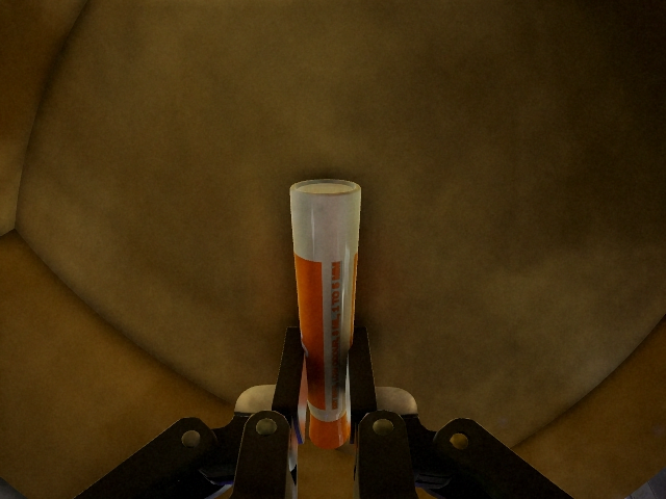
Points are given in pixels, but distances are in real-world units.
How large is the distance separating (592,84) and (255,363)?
17.6 centimetres

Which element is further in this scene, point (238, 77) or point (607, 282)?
point (607, 282)

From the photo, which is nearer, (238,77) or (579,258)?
(238,77)

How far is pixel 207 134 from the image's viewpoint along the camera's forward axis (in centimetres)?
7.8

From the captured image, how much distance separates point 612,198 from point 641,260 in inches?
2.28

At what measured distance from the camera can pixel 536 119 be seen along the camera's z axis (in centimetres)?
7.3

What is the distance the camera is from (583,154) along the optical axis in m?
0.077

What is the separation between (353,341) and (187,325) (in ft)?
0.224

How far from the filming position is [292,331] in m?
0.099

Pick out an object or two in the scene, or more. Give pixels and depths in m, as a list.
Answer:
- orange marker (324, 342): 0.085 m

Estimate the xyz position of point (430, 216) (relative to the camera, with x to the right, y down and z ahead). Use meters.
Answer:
(0.031, -0.010, 0.089)

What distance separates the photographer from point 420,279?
99 mm

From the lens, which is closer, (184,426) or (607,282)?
(184,426)

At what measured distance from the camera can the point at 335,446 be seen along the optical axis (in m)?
0.114

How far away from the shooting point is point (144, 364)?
0.367 ft

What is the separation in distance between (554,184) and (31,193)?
0.706 feet

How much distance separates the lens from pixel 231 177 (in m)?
0.083

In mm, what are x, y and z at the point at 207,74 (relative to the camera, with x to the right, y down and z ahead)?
(-36, -51, 70)
